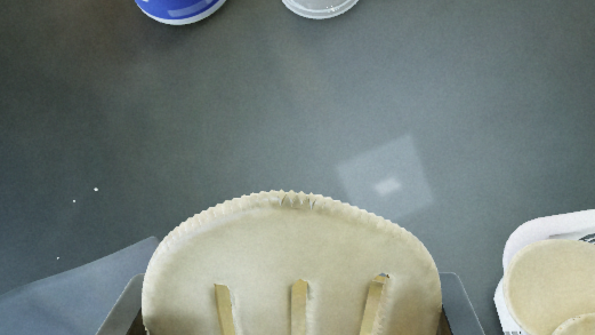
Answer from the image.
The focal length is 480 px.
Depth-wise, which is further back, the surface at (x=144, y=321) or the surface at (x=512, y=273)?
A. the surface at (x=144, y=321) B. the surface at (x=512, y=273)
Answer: B
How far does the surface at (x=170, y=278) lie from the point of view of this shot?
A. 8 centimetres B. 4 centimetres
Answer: A
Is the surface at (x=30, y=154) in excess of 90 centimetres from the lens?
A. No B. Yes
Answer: A
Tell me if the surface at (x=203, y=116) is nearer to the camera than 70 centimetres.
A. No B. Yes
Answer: B
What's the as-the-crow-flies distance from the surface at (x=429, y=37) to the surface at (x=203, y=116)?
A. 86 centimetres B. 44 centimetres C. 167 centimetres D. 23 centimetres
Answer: D
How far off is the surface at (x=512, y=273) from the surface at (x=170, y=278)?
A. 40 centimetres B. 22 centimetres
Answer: B
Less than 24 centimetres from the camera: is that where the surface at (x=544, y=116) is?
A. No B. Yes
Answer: A
